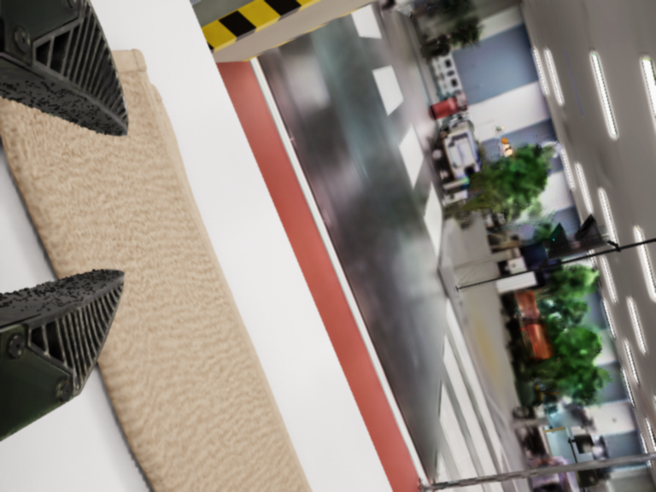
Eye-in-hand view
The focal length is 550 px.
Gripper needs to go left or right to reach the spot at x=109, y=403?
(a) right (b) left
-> (b)
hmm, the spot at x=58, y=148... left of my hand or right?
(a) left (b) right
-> (a)
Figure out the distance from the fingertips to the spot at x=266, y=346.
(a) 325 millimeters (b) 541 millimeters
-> (a)
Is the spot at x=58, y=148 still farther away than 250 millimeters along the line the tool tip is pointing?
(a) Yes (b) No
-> (b)
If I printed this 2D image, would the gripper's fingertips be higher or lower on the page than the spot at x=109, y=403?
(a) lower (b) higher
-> (b)
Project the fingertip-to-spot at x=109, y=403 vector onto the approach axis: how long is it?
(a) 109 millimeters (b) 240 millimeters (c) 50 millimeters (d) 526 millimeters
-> (a)
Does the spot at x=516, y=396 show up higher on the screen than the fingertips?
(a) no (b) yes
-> (a)
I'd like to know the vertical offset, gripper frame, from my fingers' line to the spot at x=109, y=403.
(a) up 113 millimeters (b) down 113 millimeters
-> (b)
